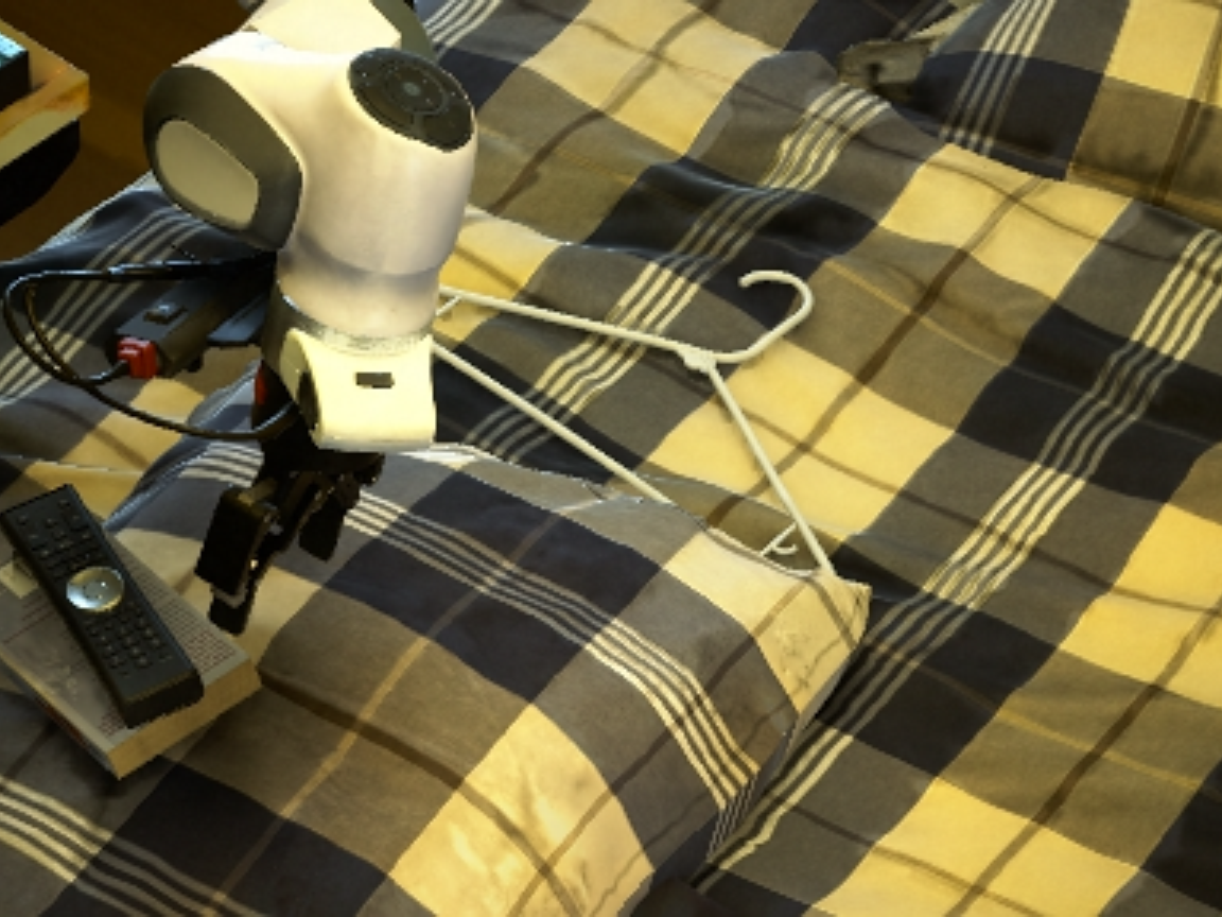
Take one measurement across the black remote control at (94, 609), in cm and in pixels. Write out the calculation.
True size ≈ 4.9 cm
Edges: (67, 627), (136, 583)
Size in the image = √((136 − 67)² + (627 − 583)²) = 82 px
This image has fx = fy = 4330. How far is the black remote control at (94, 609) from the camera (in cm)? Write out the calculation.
Depth = focal length × true size ÷ size in the image = 4330 × 4.9 ÷ 82 = 258.7 cm
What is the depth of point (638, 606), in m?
2.675
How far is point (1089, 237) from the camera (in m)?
3.126
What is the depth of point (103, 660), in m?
2.507
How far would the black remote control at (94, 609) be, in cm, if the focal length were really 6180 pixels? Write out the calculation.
Depth = focal length × true size ÷ size in the image = 6180 × 4.9 ÷ 82 = 369.3 cm
